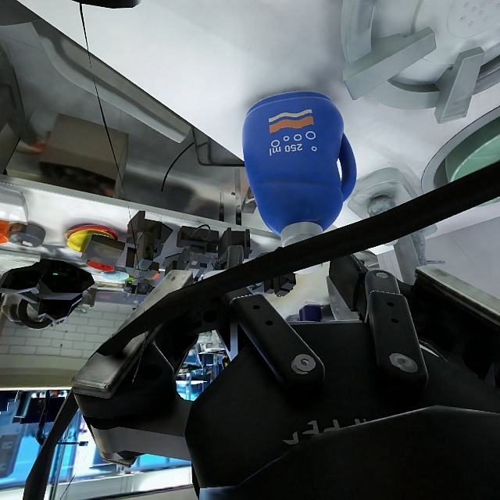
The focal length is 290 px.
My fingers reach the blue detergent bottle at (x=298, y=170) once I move 0.8 cm right, 4.7 cm up and 1.8 cm forward.
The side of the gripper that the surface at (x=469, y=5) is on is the right.
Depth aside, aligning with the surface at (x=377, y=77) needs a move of 5.7 cm right and 9.7 cm up.
